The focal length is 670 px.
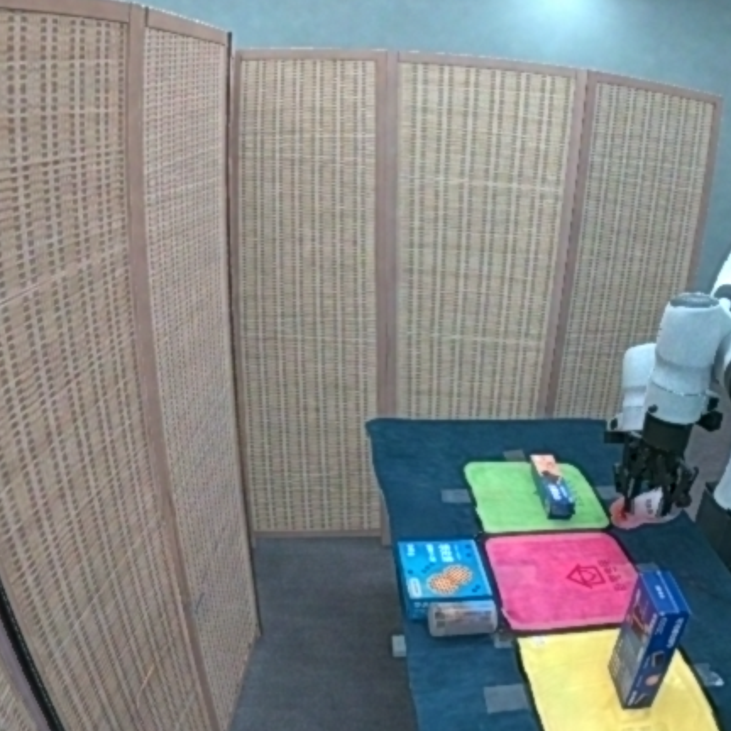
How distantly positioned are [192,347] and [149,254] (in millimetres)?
294

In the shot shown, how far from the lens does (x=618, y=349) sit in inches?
83.22

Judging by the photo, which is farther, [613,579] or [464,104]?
[464,104]

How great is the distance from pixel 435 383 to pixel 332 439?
40.4 centimetres

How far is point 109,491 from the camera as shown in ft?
3.296

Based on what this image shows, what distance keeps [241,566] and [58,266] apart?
1.175 m

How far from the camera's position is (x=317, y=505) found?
93.78 inches

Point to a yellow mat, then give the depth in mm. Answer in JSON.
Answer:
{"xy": [582, 674], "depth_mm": 984}

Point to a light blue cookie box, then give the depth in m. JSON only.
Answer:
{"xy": [435, 574], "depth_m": 1.166}

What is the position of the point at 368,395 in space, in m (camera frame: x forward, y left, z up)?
(2.215, -0.008, -0.097)

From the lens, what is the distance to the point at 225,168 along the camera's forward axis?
1.454m

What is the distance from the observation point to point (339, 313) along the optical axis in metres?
2.102

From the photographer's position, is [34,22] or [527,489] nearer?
[34,22]

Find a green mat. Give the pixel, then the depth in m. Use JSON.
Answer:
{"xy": [510, 493], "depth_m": 1.509}

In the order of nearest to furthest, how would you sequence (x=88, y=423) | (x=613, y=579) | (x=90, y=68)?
(x=90, y=68), (x=88, y=423), (x=613, y=579)

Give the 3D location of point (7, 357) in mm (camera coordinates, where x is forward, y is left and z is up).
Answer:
(739, 435, 15)

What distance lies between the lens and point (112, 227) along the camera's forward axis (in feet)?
3.114

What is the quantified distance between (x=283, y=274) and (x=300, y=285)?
0.061 meters

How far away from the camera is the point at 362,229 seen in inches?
78.47

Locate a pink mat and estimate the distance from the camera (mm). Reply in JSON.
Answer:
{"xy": [577, 572], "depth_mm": 1235}

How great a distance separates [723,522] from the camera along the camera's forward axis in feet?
4.675
